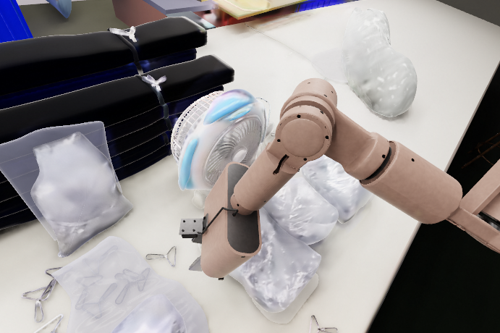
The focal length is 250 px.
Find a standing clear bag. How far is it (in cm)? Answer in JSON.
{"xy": [59, 159], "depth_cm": 44.7}
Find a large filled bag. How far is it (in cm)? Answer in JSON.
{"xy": [386, 82], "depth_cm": 108.7}
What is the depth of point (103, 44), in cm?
58.0
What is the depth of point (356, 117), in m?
1.08
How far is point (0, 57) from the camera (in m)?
0.48
